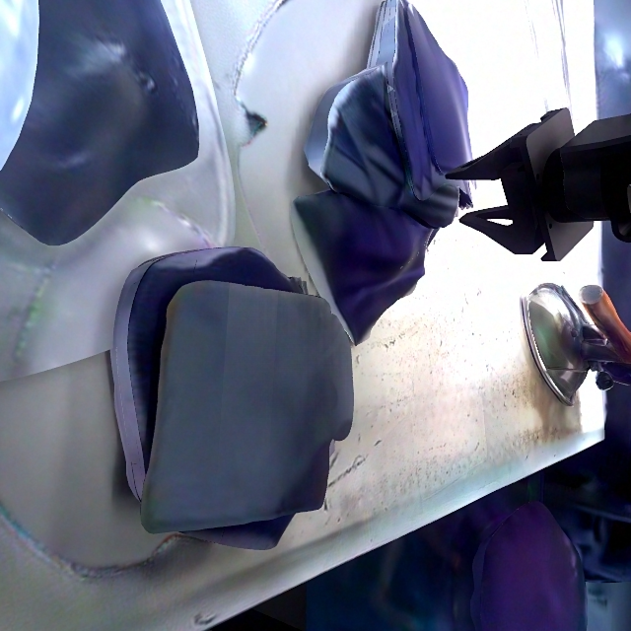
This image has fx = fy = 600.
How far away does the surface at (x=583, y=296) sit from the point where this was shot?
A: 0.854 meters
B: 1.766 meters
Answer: A
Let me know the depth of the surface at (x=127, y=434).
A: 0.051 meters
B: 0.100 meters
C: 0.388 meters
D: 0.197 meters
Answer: C
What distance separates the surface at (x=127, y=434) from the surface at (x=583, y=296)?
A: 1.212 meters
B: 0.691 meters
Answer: B
